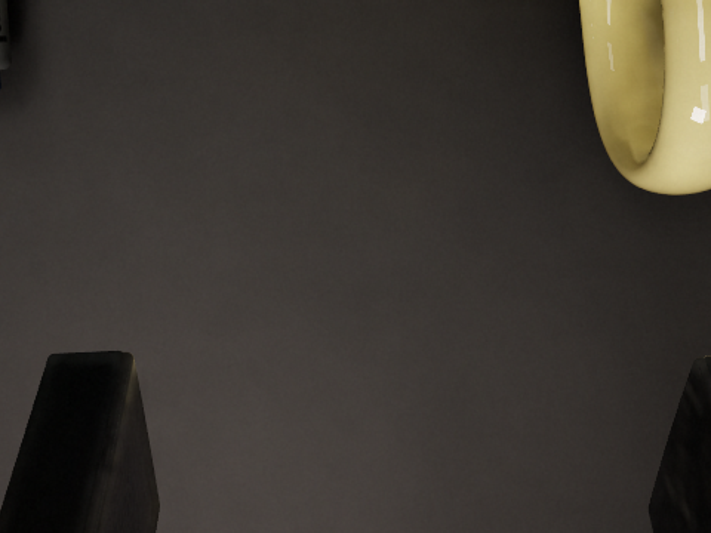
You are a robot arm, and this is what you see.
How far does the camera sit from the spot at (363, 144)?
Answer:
The camera is 230 mm from the spot at (363, 144).
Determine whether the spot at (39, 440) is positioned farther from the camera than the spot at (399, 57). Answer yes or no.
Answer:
no
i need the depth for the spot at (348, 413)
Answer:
Somewhere near 243 mm.
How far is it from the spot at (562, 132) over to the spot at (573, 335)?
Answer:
approx 45 mm
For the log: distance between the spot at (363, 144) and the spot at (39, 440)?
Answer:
roughly 156 mm
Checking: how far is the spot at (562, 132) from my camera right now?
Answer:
Depth: 231 mm.
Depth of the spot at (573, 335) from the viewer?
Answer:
About 241 mm.
